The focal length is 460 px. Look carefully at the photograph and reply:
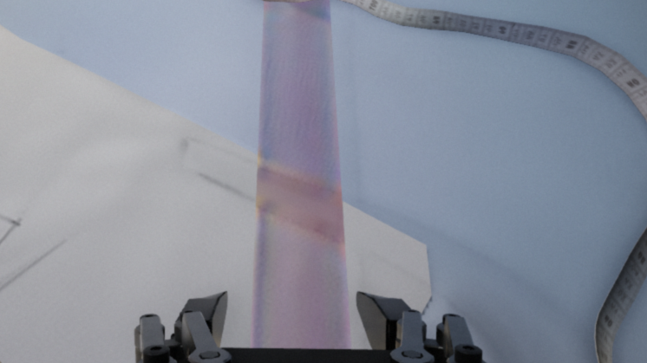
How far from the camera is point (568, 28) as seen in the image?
0.384 m

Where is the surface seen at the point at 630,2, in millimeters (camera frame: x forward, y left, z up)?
(407, -246, 145)

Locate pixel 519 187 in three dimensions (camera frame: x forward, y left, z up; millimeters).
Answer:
(303, -121, -4)

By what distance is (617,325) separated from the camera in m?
0.254

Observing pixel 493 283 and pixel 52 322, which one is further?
pixel 493 283

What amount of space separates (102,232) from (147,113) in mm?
89

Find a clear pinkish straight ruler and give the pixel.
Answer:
(292,88)

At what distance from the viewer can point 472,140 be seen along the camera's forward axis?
0.319 m

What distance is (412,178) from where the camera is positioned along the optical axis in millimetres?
299

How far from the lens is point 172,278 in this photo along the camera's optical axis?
0.248 meters

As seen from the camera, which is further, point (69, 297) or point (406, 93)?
point (406, 93)

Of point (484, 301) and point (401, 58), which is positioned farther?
point (401, 58)

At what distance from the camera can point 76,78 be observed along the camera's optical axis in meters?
0.313

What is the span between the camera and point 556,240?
286 mm

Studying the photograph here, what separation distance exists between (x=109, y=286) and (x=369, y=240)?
149 millimetres

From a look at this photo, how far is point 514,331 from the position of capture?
25.5 cm

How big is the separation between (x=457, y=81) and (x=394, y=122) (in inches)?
2.47

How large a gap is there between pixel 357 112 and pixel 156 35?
0.537ft
